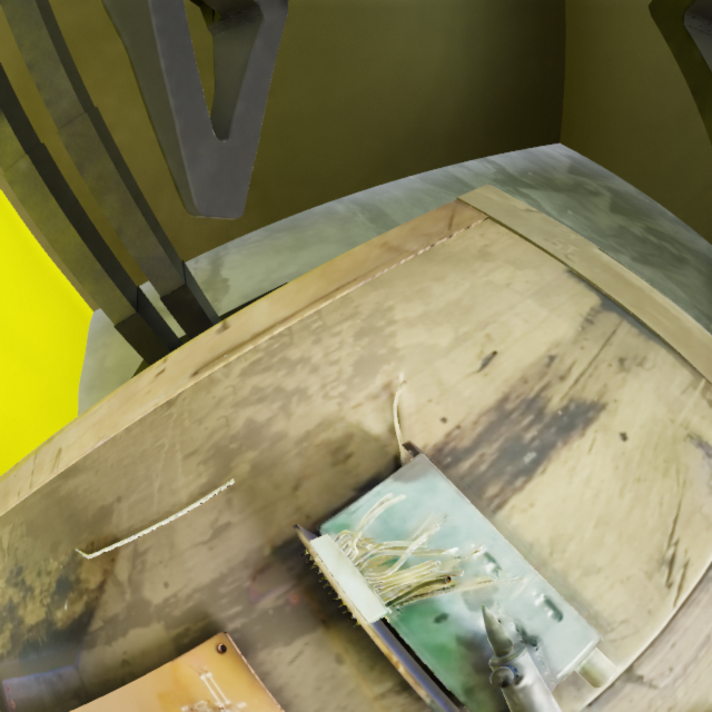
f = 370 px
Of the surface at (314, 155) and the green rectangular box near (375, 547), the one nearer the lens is the green rectangular box near (375, 547).
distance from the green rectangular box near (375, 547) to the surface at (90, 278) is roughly 55.3 cm
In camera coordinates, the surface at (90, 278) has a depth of 43.5 cm.
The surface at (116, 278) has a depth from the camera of 47.5 cm.
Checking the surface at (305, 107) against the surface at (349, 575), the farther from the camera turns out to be the surface at (305, 107).
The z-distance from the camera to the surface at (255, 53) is 6.1 cm.
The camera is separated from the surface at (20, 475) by 14.7 cm.
